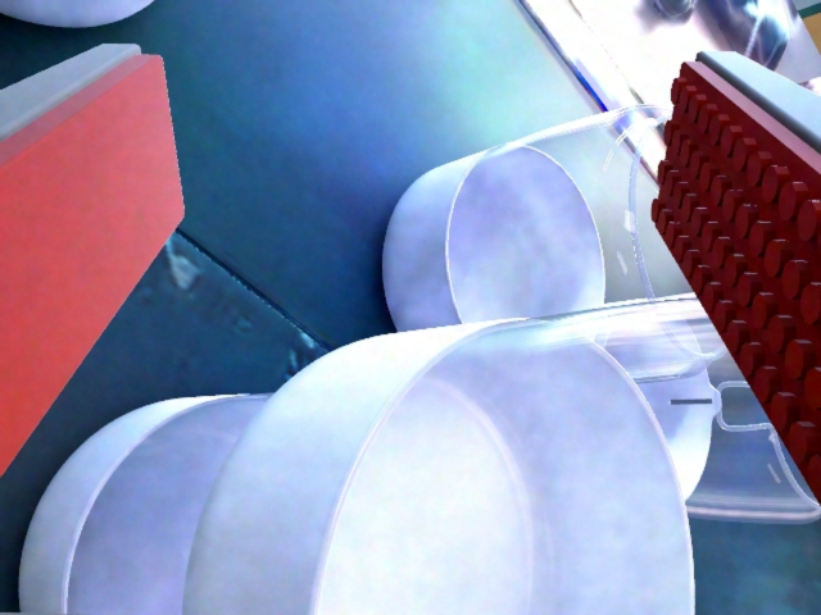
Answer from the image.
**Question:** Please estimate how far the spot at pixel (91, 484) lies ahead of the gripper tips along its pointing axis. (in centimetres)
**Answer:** 16.0 centimetres.

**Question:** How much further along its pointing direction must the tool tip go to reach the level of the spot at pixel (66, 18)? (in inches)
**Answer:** 12.5 inches.

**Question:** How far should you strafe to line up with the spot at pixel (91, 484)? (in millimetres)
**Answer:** Left: 146 millimetres.

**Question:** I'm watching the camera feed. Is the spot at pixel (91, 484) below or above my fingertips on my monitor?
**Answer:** Below.

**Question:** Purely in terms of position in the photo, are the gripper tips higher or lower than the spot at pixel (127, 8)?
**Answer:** Lower.

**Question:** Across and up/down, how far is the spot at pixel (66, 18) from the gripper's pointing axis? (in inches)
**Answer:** Left: 7.3 inches / down: 1.6 inches.

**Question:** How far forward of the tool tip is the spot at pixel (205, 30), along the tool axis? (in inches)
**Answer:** 15.9 inches.

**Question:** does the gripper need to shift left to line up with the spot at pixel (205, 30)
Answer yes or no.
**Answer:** Yes.

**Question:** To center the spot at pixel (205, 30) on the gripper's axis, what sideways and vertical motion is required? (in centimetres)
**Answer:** Left: 13.9 centimetres / down: 6.1 centimetres.

